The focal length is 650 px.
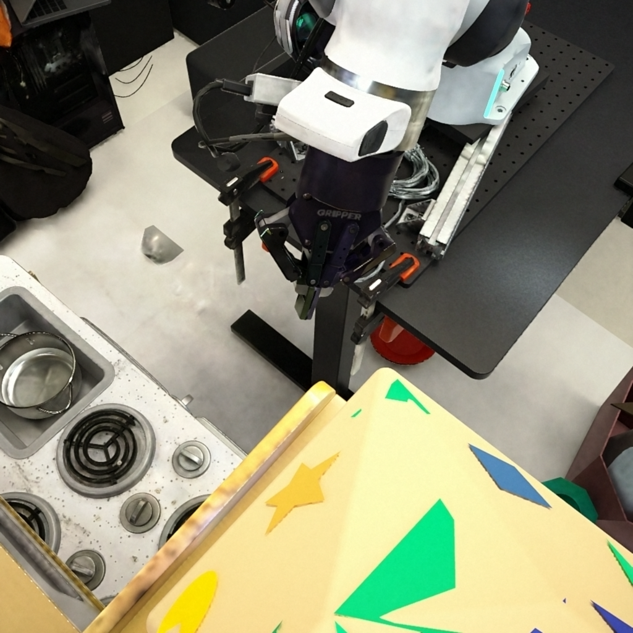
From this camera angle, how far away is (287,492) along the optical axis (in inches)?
12.25

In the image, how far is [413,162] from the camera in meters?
0.968

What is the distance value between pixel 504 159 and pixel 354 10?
626 millimetres

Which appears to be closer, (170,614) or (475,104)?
(170,614)

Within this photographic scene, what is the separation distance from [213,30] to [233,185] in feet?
4.496

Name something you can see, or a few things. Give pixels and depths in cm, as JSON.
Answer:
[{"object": "silver metal pot", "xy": [33, 382], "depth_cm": 102.0}, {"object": "hob knob", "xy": [141, 507], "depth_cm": 84.6}, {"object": "grey cable", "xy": [413, 159], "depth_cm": 96.6}]

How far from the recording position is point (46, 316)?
100.6 centimetres

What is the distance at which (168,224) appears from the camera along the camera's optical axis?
181.4 cm

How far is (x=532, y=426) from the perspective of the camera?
1540 millimetres

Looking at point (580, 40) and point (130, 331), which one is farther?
point (130, 331)

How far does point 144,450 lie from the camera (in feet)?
2.950

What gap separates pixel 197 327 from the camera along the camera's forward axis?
5.416 ft

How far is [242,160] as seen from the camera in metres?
0.997

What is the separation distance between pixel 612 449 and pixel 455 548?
1203 mm

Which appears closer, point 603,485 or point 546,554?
point 546,554

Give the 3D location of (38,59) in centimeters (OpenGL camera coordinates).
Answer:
(-71.9, 66.4, -166.7)

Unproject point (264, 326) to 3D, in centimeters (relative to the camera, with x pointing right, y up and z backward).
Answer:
(-13.1, -2.6, -161.7)

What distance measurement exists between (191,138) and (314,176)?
583 millimetres
